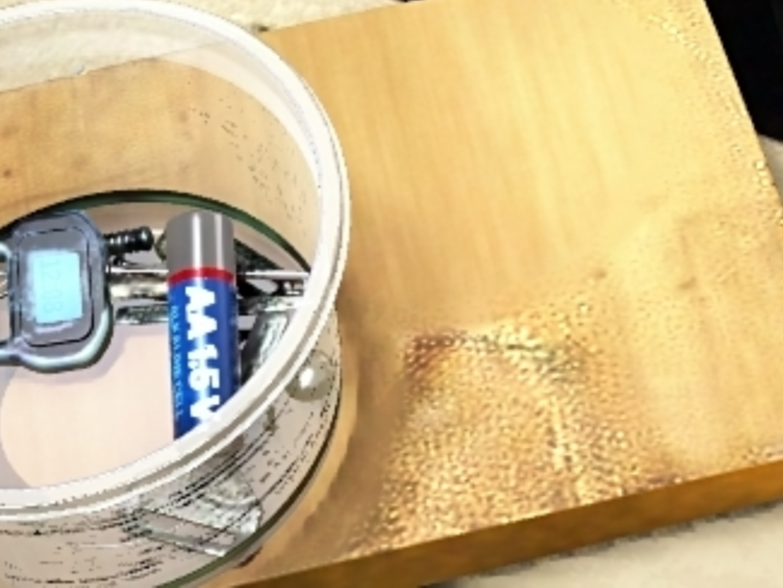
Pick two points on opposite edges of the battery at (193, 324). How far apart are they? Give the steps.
Actual size ≈ 1.4 cm
Edge pixels: (168, 325), (238, 323)
Size in the image = sqrt((238 - 168)^2 + (325 - 323)^2) = 70 px
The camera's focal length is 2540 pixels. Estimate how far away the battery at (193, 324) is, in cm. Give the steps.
Depth = focal length * actual size / size in the image = 2540 * 1.4 / 70 = 50.8 cm
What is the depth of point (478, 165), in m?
0.55
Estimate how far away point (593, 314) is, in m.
0.53
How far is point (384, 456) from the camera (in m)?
0.51
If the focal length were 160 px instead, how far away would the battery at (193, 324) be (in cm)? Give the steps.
Depth = focal length * actual size / size in the image = 160 * 1.4 / 70 = 3.2 cm
